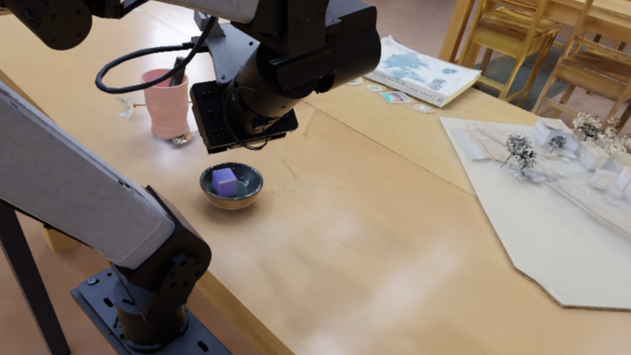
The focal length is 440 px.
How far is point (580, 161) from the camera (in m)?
0.86
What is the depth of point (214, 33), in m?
0.44
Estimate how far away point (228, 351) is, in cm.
45.0
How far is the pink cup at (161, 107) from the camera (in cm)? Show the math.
Physical size ≈ 6.9 cm
Opposite edges: (147, 110), (188, 104)
Size in pixels = √((188 − 147)² + (110 − 104)²) = 41 px
Distance = focal length × physical size ÷ size in pixels = 440 × 6.9 ÷ 41 = 74.0 cm
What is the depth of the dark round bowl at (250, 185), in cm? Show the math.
Physical size ≈ 8.9 cm
Opposite edges: (200, 185), (262, 185)
Size in pixels = 262 − 200 = 62 px
Distance = focal length × physical size ÷ size in pixels = 440 × 8.9 ÷ 62 = 63.2 cm
